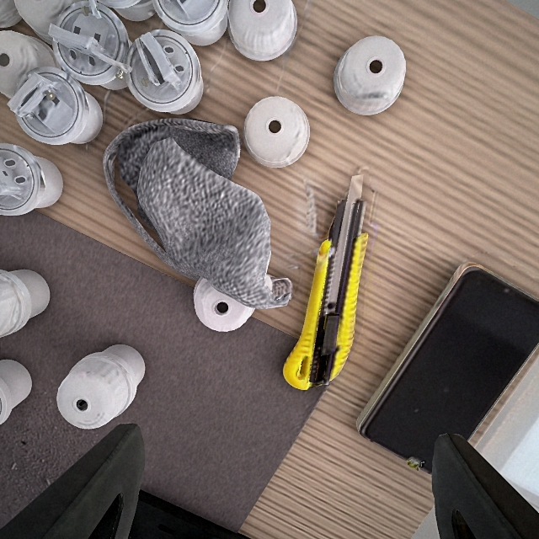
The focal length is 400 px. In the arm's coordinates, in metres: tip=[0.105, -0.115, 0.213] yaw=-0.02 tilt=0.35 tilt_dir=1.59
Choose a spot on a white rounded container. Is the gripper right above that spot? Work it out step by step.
White rounded container: pixel (131, 367)
Spot straight below the gripper: (290, 293)
Error right in the image ≈ -0.121 m
Error up in the image ≈ -0.070 m
Image right, in the arm's axes = (cos(yaw), sin(yaw)) = (cos(-0.02), sin(-0.02)) = (1.000, -0.020)
Image up, in the arm's axes = (-sin(yaw), cos(yaw)) = (0.020, 1.000)
Move = error right × image right + error up × image up = -0.121 × (1.000, -0.020) + (-0.070) × (0.020, 1.000) = (-0.122, -0.068) m
Target = tip + move = (0.105, -0.115) + (-0.122, -0.068) = (-0.017, -0.183) m
Length of the move = √((-0.122)² + (-0.068)²) = 0.140 m
Lined up (within 0.02 m)? 0.140 ≥ 0.02, so no
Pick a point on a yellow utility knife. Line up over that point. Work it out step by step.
Yellow utility knife: pixel (319, 368)
Spot straight below the gripper: (290, 293)
Error right in the image ≈ 0.024 m
Error up in the image ≈ -0.068 m
Image right, in the arm's axes = (cos(yaw), sin(yaw)) = (cos(-0.02), sin(-0.02)) = (1.000, -0.020)
Image up, in the arm's axes = (-sin(yaw), cos(yaw)) = (0.020, 1.000)
Move = error right × image right + error up × image up = 0.024 × (1.000, -0.020) + (-0.068) × (0.020, 1.000) = (0.023, -0.068) m
Target = tip + move = (0.105, -0.115) + (0.023, -0.068) = (0.128, -0.183) m
Length of the move = √(0.023² + (-0.068)²) = 0.072 m
Already lined up (within 0.02 m)? 0.072 ≥ 0.02, so no
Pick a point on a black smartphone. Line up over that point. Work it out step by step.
Black smartphone: pixel (427, 399)
Spot straight below the gripper: (290, 293)
Error right in the image ≈ 0.110 m
Error up in the image ≈ -0.090 m
Image right, in the arm's axes = (cos(yaw), sin(yaw)) = (cos(-0.02), sin(-0.02)) = (1.000, -0.020)
Image up, in the arm's axes = (-sin(yaw), cos(yaw)) = (0.020, 1.000)
Move = error right × image right + error up × image up = 0.110 × (1.000, -0.020) + (-0.090) × (0.020, 1.000) = (0.108, -0.092) m
Target = tip + move = (0.105, -0.115) + (0.108, -0.092) = (0.213, -0.207) m
Length of the move = √(0.108² + (-0.092)²) = 0.142 m
Already lined up (within 0.02 m)? 0.142 ≥ 0.02, so no
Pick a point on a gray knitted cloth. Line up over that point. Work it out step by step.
Gray knitted cloth: pixel (208, 244)
Spot straight below the gripper: (290, 293)
Error right in the image ≈ -0.059 m
Error up in the image ≈ 0.029 m
Image right, in the arm's axes = (cos(yaw), sin(yaw)) = (cos(-0.02), sin(-0.02)) = (1.000, -0.020)
Image up, in the arm's axes = (-sin(yaw), cos(yaw)) = (0.020, 1.000)
Move = error right × image right + error up × image up = -0.059 × (1.000, -0.020) + 0.029 × (0.020, 1.000) = (-0.058, 0.030) m
Target = tip + move = (0.105, -0.115) + (-0.058, 0.030) = (0.047, -0.085) m
Length of the move = √((-0.058)² + 0.030²) = 0.065 m
Already lined up (within 0.02 m)? 0.065 ≥ 0.02, so no
